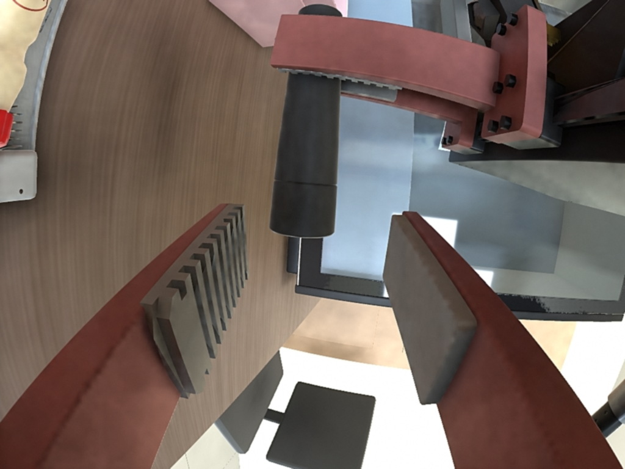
> If I'm looking through this camera, how far away is the black cylinder near (302, 126), in millimeters? Reply in plain English.
The depth is 87 millimetres.
> What's the distance between the spot at pixel (66, 226) and the black cylinder near (302, 126), in millimeters? Reply in plain English.
Around 91 millimetres.
> Estimate the camera's range to the spot at pixel (598, 192). Use millimeters. Reply in plain English.
It's about 64 millimetres away.
> Verify: the spot at pixel (447, 287) has smaller depth from the camera than the spot at pixel (190, 184). Return a boolean.
true
> Is distance camera to the spot at pixel (232, 174) smaller than 120 millimetres? Return a boolean.
false
